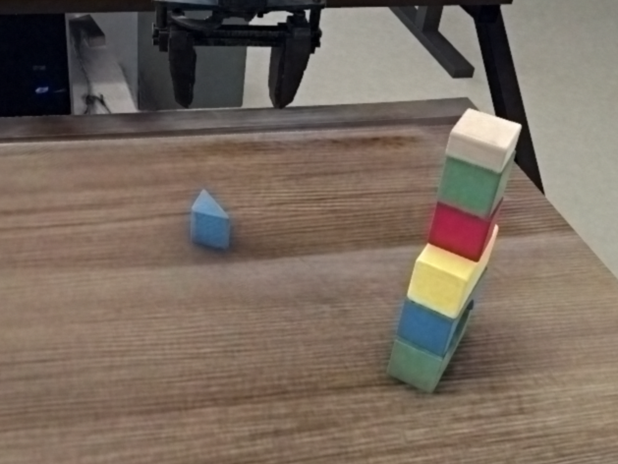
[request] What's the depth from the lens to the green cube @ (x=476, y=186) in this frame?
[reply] The green cube @ (x=476, y=186) sits about 40.2 cm away.
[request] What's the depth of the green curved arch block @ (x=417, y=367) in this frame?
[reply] The green curved arch block @ (x=417, y=367) sits about 46.3 cm away.
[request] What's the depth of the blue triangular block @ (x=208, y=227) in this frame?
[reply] The blue triangular block @ (x=208, y=227) sits about 54.0 cm away.
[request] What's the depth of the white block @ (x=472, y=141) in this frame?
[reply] The white block @ (x=472, y=141) sits about 38.7 cm away.
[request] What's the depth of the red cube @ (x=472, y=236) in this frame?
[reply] The red cube @ (x=472, y=236) sits about 42.0 cm away.
